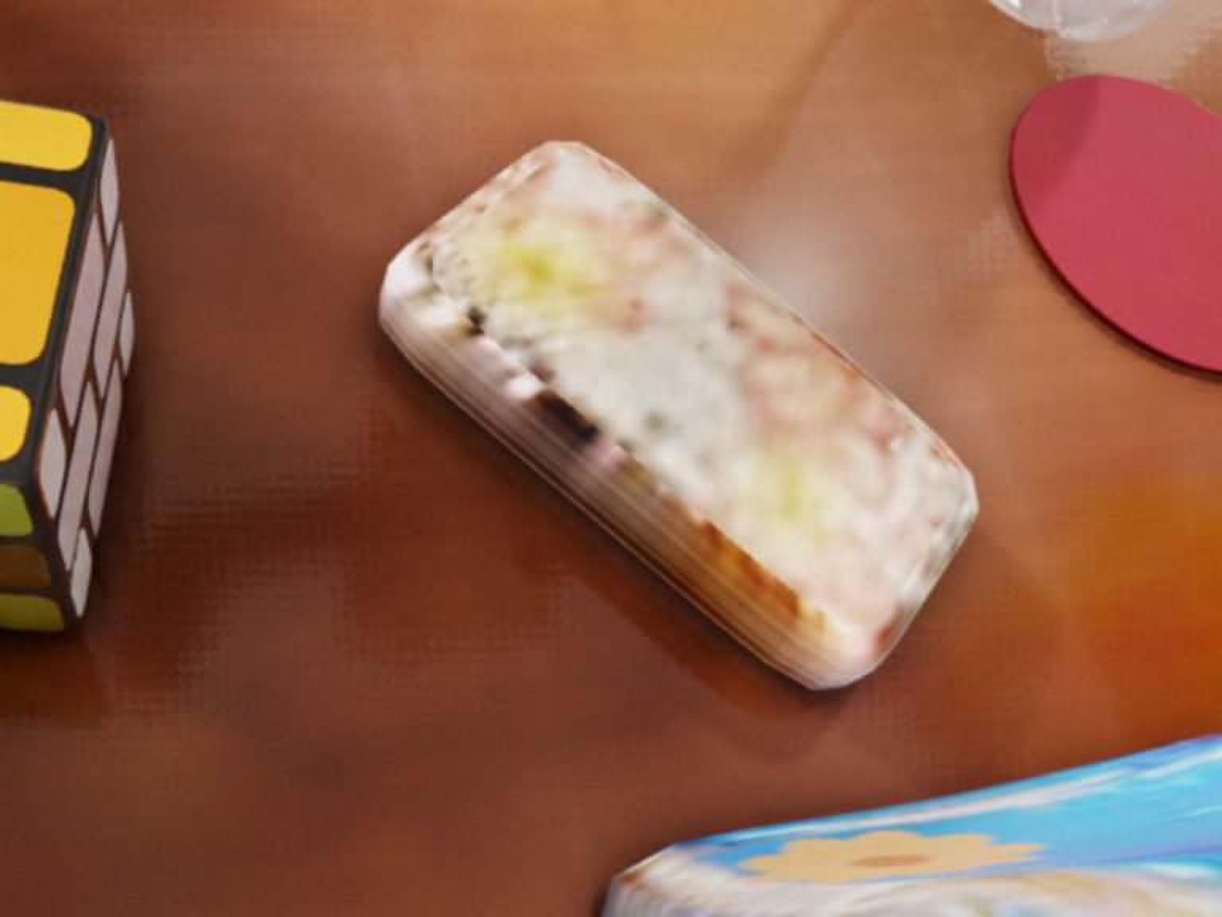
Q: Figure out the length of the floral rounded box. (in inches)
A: 4.0
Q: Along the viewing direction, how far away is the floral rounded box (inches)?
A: 7.9
